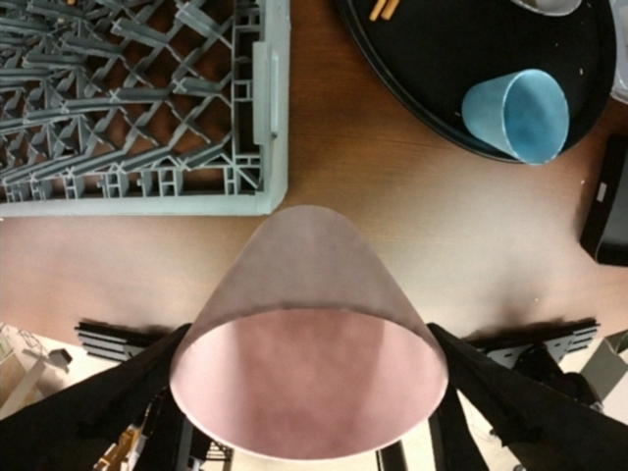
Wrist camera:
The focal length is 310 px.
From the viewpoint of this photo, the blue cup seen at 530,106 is 8.5 inches away.
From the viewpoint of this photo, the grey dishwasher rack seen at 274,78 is 7.7 inches away.
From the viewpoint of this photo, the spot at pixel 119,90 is 6.5 inches away.
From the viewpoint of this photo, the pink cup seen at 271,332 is 5.3 inches away.
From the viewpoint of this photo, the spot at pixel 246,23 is 9.0 inches away.
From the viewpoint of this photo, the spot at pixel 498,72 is 9.4 inches away.
